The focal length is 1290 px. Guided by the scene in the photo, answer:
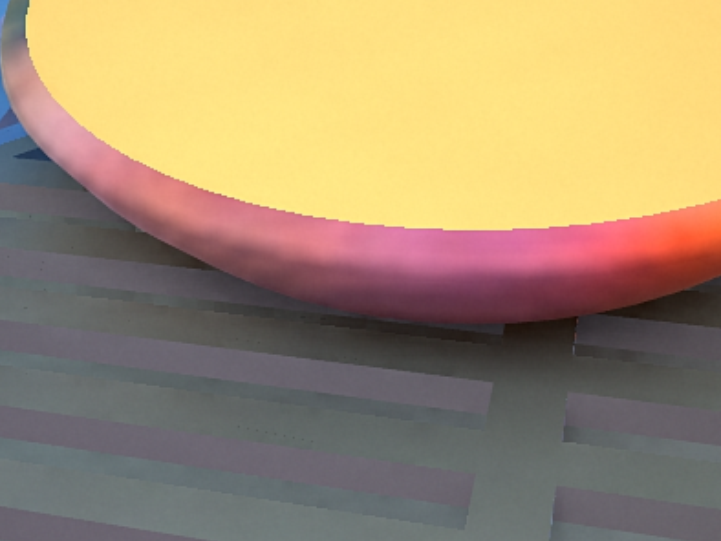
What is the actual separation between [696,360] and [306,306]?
0.06 meters

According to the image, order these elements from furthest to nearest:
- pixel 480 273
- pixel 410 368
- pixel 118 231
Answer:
pixel 118 231 > pixel 410 368 > pixel 480 273

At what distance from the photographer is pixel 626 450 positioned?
166 mm

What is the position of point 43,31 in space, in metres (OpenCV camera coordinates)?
(-0.050, -0.038, 0.202)

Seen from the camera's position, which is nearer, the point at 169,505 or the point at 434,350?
the point at 169,505

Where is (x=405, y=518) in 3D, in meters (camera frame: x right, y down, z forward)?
(0.006, 0.031, 0.163)

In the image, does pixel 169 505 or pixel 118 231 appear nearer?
pixel 169 505

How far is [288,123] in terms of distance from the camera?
17.8 cm

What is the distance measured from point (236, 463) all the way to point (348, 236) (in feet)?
0.12

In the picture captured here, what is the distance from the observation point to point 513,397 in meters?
0.17

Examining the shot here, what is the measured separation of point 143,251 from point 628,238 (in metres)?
0.08

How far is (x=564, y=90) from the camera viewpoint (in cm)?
18.2

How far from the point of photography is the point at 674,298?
7.45 inches

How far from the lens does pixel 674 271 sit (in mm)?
160

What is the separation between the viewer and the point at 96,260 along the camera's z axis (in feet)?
0.66

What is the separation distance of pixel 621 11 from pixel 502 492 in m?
0.08

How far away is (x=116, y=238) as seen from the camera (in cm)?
20.4

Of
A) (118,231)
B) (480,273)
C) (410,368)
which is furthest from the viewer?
(118,231)

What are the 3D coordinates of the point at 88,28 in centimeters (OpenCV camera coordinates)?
(-4.3, -3.8, 20.2)

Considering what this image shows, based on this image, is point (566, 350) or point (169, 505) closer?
point (169, 505)

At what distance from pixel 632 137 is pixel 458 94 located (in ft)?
0.08

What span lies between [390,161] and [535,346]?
0.03 metres

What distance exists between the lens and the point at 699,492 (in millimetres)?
160
